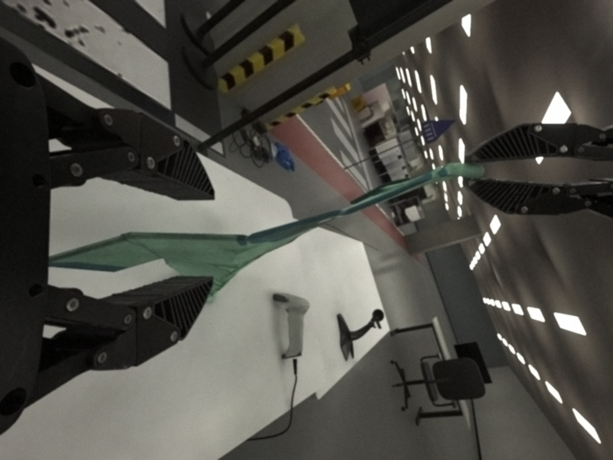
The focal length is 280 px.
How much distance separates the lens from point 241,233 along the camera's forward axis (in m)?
0.710

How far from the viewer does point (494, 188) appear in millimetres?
247

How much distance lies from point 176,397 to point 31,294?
457 mm

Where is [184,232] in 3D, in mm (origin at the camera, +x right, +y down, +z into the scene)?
(-237, 4, 551)

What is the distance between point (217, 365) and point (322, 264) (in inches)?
29.96

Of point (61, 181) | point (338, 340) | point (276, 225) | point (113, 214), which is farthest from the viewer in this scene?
point (338, 340)

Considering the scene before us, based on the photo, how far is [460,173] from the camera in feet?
0.822

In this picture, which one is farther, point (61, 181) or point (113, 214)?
point (113, 214)

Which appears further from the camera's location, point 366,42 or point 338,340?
point 366,42

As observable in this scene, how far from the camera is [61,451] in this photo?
30.3cm

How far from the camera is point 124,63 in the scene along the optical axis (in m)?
1.559

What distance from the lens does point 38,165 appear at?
64 millimetres

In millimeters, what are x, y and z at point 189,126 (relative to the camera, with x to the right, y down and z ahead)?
(-773, -682, 1873)

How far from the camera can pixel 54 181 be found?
8.1cm

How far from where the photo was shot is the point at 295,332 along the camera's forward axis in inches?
27.10

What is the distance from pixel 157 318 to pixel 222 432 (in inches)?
18.54

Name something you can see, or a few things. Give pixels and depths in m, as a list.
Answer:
- black stand (349, 337): 1.141 m
- barcode scanner (299, 307): 0.700 m
